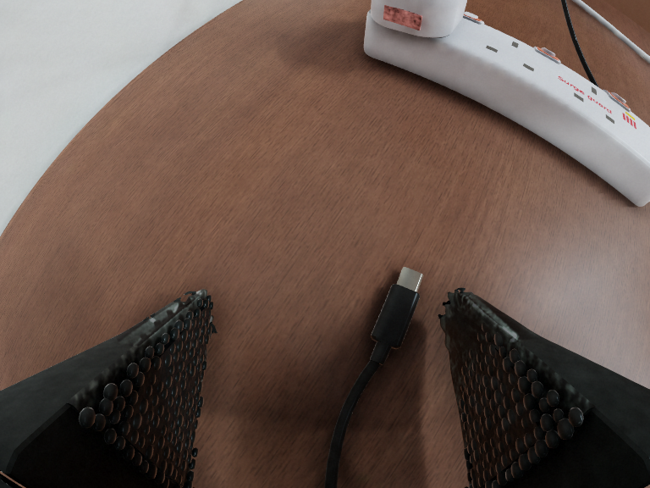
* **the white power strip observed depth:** 12.4 centimetres
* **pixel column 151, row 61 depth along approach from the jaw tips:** 15.3 centimetres
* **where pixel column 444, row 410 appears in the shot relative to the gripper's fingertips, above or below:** Below
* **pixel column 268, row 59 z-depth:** 17.5 centimetres
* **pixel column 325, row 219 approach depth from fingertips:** 4.3 centimetres
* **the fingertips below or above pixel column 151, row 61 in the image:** Below
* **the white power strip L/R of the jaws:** Right
